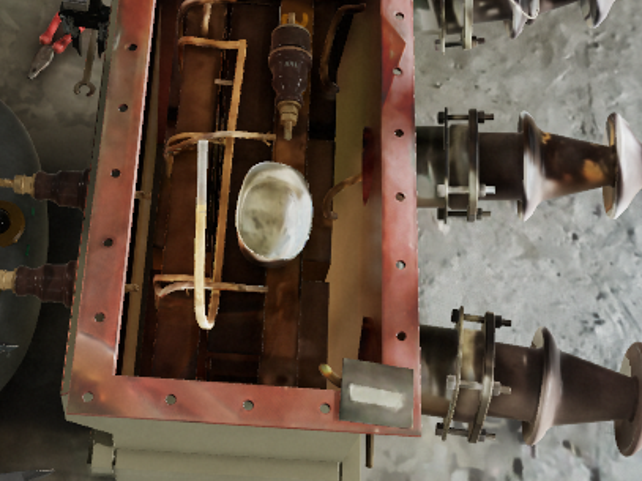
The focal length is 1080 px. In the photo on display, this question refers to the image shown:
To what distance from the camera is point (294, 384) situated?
46.24 inches

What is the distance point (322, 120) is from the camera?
1409 mm

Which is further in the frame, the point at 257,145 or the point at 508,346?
the point at 257,145

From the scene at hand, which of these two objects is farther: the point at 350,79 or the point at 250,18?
the point at 350,79

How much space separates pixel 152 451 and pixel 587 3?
0.800 metres

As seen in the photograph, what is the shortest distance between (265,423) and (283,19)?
565 mm

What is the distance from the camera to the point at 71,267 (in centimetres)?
117.8

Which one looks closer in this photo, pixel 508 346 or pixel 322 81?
pixel 508 346

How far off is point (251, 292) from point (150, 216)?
0.617 meters

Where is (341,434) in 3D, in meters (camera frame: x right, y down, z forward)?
(0.023, 0.218, 1.213)

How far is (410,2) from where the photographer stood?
1.314m

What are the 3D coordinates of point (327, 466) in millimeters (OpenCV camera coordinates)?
(8, 275, 1317)

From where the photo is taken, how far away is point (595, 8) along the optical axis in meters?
1.384

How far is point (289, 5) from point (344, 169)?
236 mm

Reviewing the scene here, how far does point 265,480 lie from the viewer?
1.313 m

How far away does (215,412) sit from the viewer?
3.463 feet

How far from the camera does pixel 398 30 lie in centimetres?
129.2

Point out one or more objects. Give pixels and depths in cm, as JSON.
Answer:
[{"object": "grey metal plate", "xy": [368, 380], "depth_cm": 109.1}, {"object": "white tub", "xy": [283, 229], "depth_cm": 125.0}, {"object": "small insulator", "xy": [289, 101], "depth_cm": 128.9}, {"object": "open topped transformer tank", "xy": [243, 349], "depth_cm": 118.3}]
